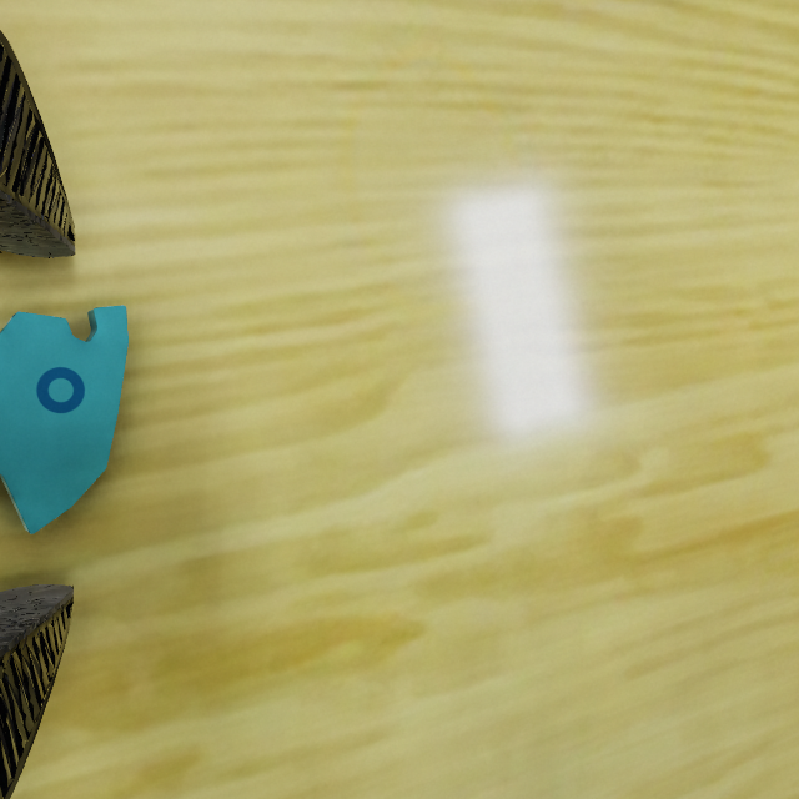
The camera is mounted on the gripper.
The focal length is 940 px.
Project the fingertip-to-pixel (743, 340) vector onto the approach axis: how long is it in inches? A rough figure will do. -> 5
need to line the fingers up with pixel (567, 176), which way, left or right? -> right
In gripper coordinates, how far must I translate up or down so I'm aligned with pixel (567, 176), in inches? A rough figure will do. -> 3 up
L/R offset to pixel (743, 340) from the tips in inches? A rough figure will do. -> 7 to the right
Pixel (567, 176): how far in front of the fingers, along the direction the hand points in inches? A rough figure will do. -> 4
